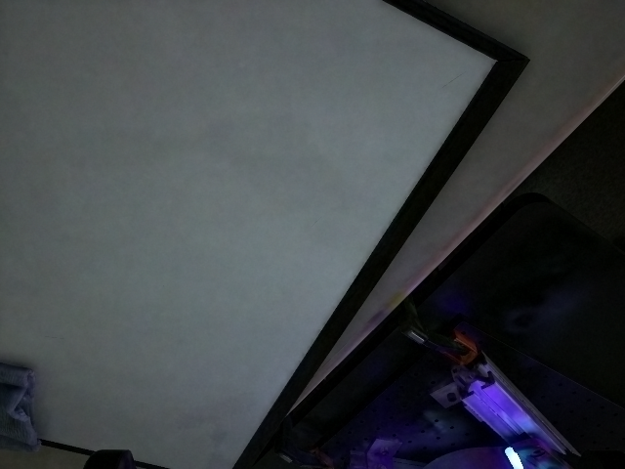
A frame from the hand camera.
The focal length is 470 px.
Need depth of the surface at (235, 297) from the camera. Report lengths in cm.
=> 42.4
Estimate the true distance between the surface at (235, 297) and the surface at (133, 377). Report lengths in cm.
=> 15.8
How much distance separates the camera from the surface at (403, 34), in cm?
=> 30.6
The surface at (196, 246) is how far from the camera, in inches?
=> 15.5
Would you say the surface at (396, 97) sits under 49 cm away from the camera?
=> Yep
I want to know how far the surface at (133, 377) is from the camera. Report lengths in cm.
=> 48.2
